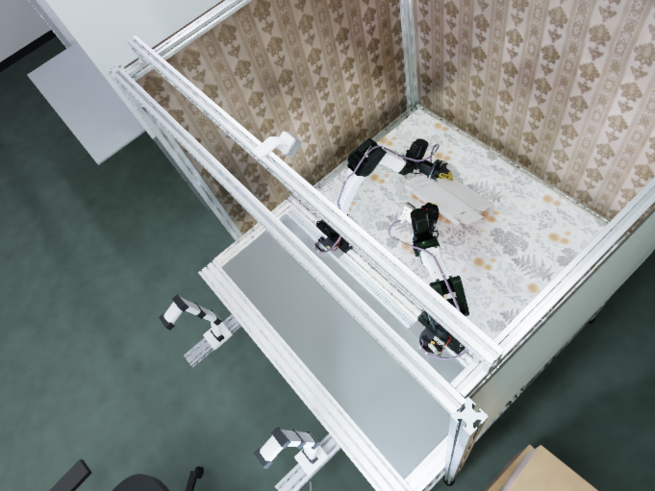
point (617, 476) depth (from camera) ... 2.0m
depth of point (273, 392) ... 2.5m
which nearer point (196, 151) vs point (454, 71) ... point (196, 151)
point (202, 204) distance to camera ... 3.3m
camera-to-point (526, 482) distance ... 1.4m
dist point (196, 151) to point (202, 204) ... 2.3m
